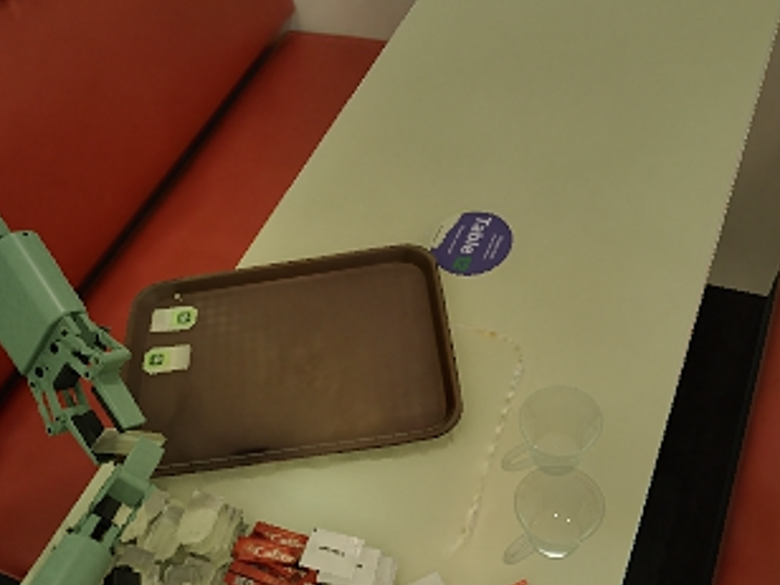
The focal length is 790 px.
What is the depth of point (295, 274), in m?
1.07
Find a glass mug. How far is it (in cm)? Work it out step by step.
Pixel: (560, 522)
Edges: (553, 465), (553, 559)
Size in pixels = 559 - 465 = 94 px
Real size ~ 9.2 cm
Depth = focal length * real size / size in pixels = 790 * 9.2 / 94 = 77.3 cm
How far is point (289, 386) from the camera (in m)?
0.97
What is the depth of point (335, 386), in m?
0.96
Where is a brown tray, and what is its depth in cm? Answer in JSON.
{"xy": [249, 383], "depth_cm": 98.4}
